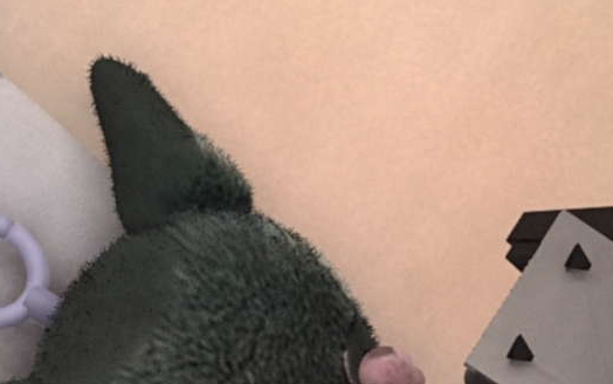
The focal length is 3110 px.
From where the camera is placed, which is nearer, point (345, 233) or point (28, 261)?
point (28, 261)

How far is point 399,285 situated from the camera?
64.3cm

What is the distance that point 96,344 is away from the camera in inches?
22.45

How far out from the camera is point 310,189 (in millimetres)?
646

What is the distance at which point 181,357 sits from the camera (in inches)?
22.25

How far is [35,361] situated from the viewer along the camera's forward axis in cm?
57.9

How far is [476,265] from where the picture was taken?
647 millimetres

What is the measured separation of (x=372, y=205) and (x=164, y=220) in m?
0.072

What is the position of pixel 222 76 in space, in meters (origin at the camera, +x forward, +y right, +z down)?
(0.650, -0.017, -0.024)

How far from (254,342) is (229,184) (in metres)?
0.040

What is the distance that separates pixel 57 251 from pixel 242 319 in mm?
59

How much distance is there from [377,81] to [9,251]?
9.1cm

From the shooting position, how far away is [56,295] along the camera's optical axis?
0.611 metres

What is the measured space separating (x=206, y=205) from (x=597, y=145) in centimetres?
10.5

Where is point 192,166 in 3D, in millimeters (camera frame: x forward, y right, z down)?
(592, -22, -5)

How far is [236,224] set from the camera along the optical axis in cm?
58.7

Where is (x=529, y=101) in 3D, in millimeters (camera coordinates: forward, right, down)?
(658, 47, -19)

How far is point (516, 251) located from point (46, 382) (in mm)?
94

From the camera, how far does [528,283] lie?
438 mm
